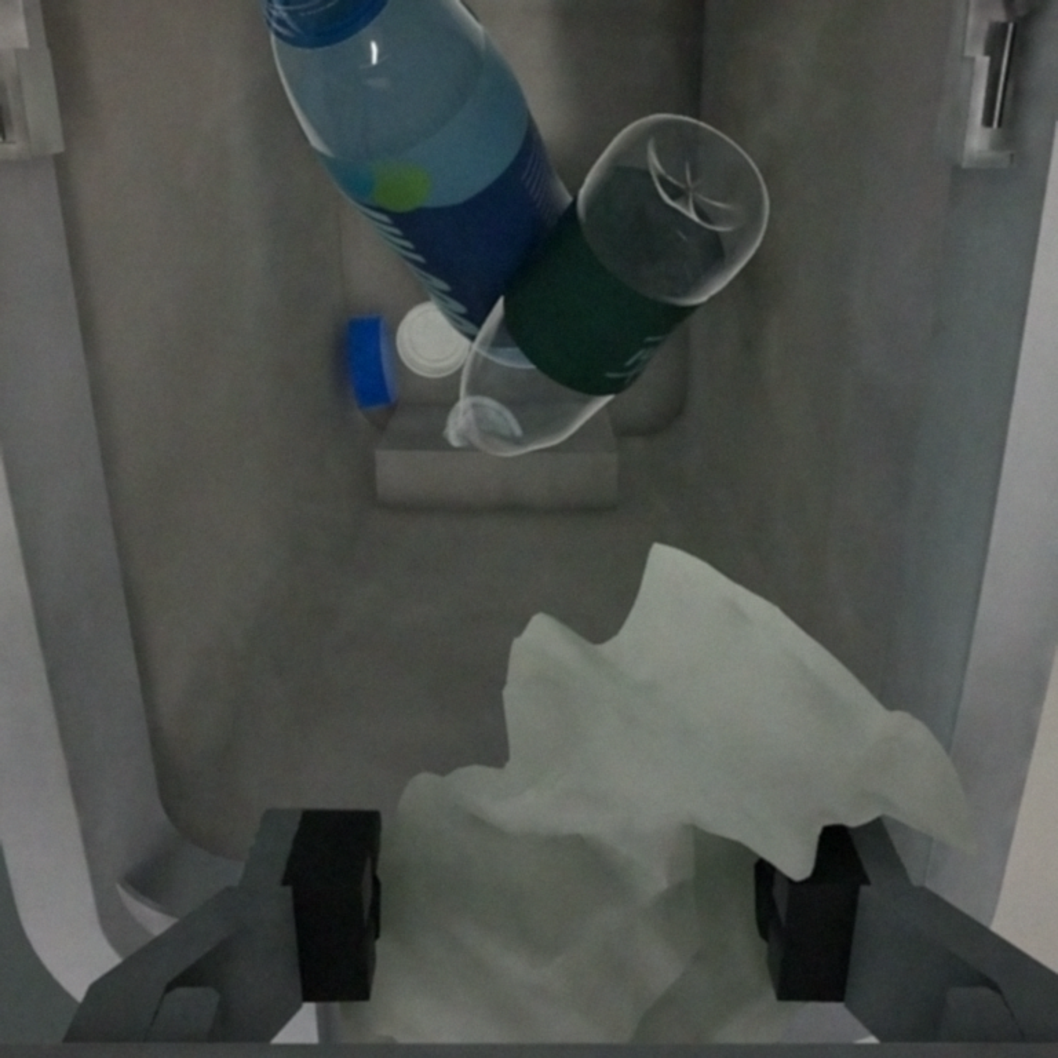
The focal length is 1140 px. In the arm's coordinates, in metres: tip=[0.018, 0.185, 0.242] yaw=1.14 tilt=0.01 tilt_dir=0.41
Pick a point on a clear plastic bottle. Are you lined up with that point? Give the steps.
Clear plastic bottle: pixel (677, 212)
Spot straight below the gripper: (541, 369)
Gap right in the image ≈ 0.039 m
Gap up in the image ≈ 0.055 m
Image right, in the arm's axes = (cos(yaw), sin(yaw)) = (cos(1.14), sin(1.14)) = (0.418, 0.909)
Image up, in the arm's axes = (-sin(yaw), cos(yaw)) = (-0.909, 0.418)
Move = gap right · image right + gap up · image up = 0.039 · (0.418, 0.909) + 0.055 · (-0.909, 0.418) = (-0.034, 0.058) m
Target = tip + move = (0.018, 0.185) + (-0.034, 0.058) = (-0.016, 0.243) m
Length of the move = √((-0.034)² + 0.058²) = 0.067 m
Lined up (within 0.02 m)? 0.067 ≥ 0.02, so no
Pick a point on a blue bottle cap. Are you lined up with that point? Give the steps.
Blue bottle cap: pixel (374, 339)
Spot straight below the gripper: (541, 369)
Gap right in the image ≈ -0.068 m
Gap up in the image ≈ -0.014 m (measured in the arm's xy plane; from this camera angle, the point appears above the landing spot)
Image right, in the arm's axes = (cos(yaw), sin(yaw)) = (cos(1.14), sin(1.14)) = (0.418, 0.909)
Image up, in the arm's axes = (-sin(yaw), cos(yaw)) = (-0.909, 0.418)
Move = gap right · image right + gap up · image up = -0.068 · (0.418, 0.909) + (-0.014) · (-0.909, 0.418) = (-0.016, -0.068) m
Target = tip + move = (0.018, 0.185) + (-0.016, -0.068) = (0.002, 0.117) m
Length of the move = √((-0.016)² + (-0.068)²) = 0.070 m
Lined up (within 0.02 m)? 0.070 ≥ 0.02, so no
